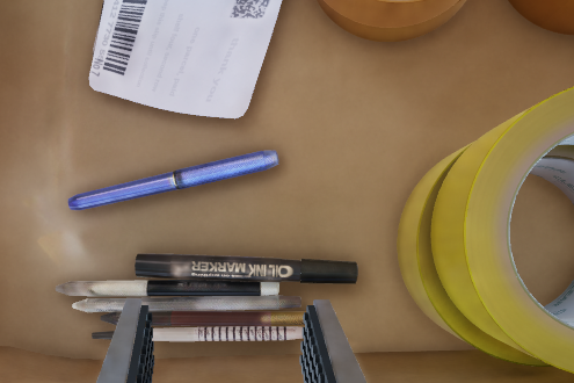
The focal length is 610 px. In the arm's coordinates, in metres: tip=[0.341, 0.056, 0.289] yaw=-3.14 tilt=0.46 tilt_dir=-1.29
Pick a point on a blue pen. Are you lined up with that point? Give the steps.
Blue pen: at (197, 178)
Where the gripper would land: (262, 284)
Error right in the image ≈ -0.039 m
Error up in the image ≈ 0.065 m
Image right, in the arm's axes = (cos(yaw), sin(yaw)) = (cos(-3.14), sin(-3.14)) = (-1.000, -0.002)
Image up, in the arm's axes = (-sin(yaw), cos(yaw)) = (0.002, -1.000)
Move = error right × image right + error up × image up = -0.039 × (-1.000, -0.002) + 0.065 × (0.002, -1.000) = (0.039, -0.065) m
Goal = tip + move = (0.341, 0.056) + (0.039, -0.065) = (0.380, -0.009) m
Distance to move = √(0.039² + (-0.065)²) = 0.076 m
Lined up (within 0.02 m)? 0.076 ≥ 0.02, so no
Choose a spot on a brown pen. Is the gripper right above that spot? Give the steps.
Brown pen: at (162, 320)
Where the gripper would land: (262, 284)
Error right in the image ≈ -0.061 m
Error up in the image ≈ -0.023 m
Image right, in the arm's axes = (cos(yaw), sin(yaw)) = (cos(-3.14), sin(-3.14)) = (-1.000, -0.002)
Image up, in the arm's axes = (-sin(yaw), cos(yaw)) = (0.002, -1.000)
Move = error right × image right + error up × image up = -0.061 × (-1.000, -0.002) + (-0.023) × (0.002, -1.000) = (0.061, 0.023) m
Goal = tip + move = (0.341, 0.056) + (0.061, 0.023) = (0.402, 0.079) m
Distance to move = √(0.061² + 0.023²) = 0.065 m
Lined up (within 0.02 m)? 0.065 ≥ 0.02, so no
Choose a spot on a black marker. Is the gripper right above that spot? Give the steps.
Black marker: at (217, 266)
Where the gripper would land: (262, 284)
Error right in the image ≈ -0.026 m
Error up in the image ≈ 0.012 m
Image right, in the arm's axes = (cos(yaw), sin(yaw)) = (cos(-3.14), sin(-3.14)) = (-1.000, -0.002)
Image up, in the arm's axes = (-sin(yaw), cos(yaw)) = (0.002, -1.000)
Move = error right × image right + error up × image up = -0.026 × (-1.000, -0.002) + 0.012 × (0.002, -1.000) = (0.026, -0.012) m
Goal = tip + move = (0.341, 0.056) + (0.026, -0.012) = (0.367, 0.044) m
Distance to move = √(0.026² + (-0.012)²) = 0.029 m
Lined up (within 0.02 m)? 0.029 ≥ 0.02, so no
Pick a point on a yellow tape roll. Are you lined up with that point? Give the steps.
Yellow tape roll: at (487, 304)
Where the gripper would land: (262, 284)
Error right in the image ≈ 0.097 m
Error up in the image ≈ 0.001 m
Image right, in the arm's axes = (cos(yaw), sin(yaw)) = (cos(-3.14), sin(-3.14)) = (-1.000, -0.002)
Image up, in the arm's axes = (-sin(yaw), cos(yaw)) = (0.002, -1.000)
Move = error right × image right + error up × image up = 0.097 × (-1.000, -0.002) + 0.001 × (0.002, -1.000) = (-0.097, -0.001) m
Goal = tip + move = (0.341, 0.056) + (-0.097, -0.001) = (0.244, 0.055) m
Distance to move = √((-0.097)² + (-0.001)²) = 0.097 m
Lined up (within 0.02 m)? 0.097 ≥ 0.02, so no
